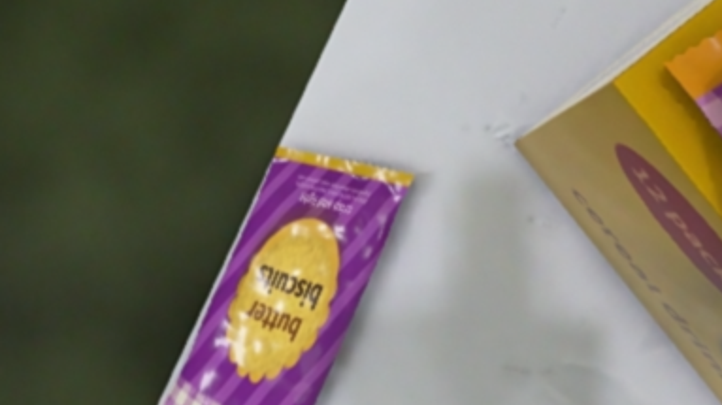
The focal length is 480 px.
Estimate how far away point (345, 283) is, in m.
0.246
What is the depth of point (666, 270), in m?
0.202
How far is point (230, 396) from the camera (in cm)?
24.3
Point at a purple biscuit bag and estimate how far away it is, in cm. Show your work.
Pixel: (264, 330)
Endpoints: (213, 295), (341, 348)
Apparent span = sqrt((341 - 213)^2 + (348 - 295)^2) = 139 px
Real span ≈ 7.2 cm
Depth = focal length * real span / apparent span = 480 * 7.2 / 139 = 24.9 cm
